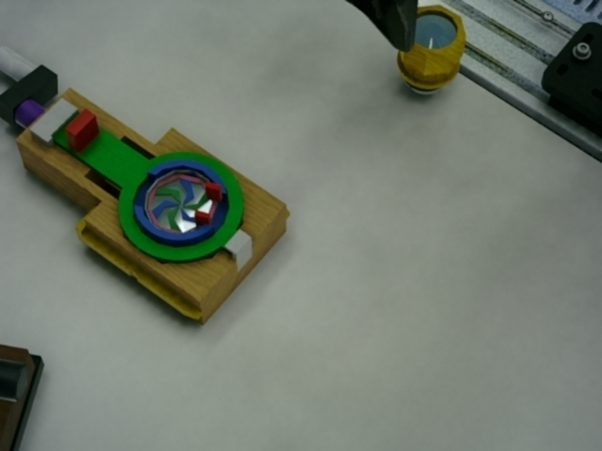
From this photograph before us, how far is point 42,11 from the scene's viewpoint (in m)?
1.02

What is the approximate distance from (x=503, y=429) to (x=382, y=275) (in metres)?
0.13

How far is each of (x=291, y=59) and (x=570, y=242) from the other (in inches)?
9.79

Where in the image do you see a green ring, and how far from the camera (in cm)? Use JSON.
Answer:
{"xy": [129, 167], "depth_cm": 90.4}

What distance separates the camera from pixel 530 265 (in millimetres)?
919

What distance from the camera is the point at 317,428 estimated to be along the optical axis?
860mm

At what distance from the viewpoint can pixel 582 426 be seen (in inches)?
33.98

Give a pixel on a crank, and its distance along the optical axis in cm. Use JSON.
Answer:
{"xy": [34, 88], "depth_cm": 95.2}

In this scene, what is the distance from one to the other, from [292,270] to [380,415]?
120 mm

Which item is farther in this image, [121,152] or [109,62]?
[109,62]

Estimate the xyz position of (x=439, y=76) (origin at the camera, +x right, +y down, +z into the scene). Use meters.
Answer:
(0.100, -0.108, 0.958)

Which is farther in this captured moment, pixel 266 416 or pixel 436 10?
pixel 436 10

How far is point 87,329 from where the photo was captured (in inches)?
35.15

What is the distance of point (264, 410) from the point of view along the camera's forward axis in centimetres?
86.6

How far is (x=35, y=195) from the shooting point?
3.092 feet

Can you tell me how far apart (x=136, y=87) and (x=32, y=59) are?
83mm

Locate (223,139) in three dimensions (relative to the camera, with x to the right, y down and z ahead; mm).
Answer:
(-57, -62, 967)

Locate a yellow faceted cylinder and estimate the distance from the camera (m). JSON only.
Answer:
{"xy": [428, 60], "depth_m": 0.933}

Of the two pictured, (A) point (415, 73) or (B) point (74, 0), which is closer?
(A) point (415, 73)

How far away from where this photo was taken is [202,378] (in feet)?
2.88
